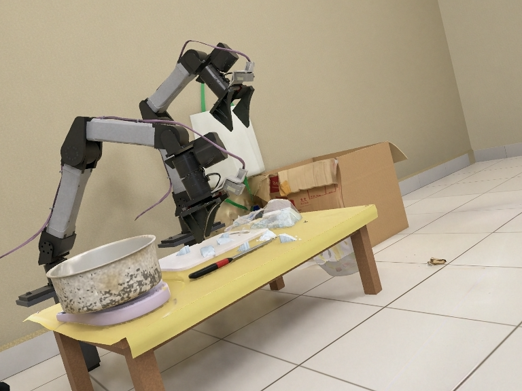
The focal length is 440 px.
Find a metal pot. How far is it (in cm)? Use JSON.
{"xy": [105, 289], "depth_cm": 71.8}
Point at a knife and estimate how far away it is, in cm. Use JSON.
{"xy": [227, 261], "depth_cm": 95.3}
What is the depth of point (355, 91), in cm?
236.3
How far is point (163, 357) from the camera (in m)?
1.16
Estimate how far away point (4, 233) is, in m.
1.36
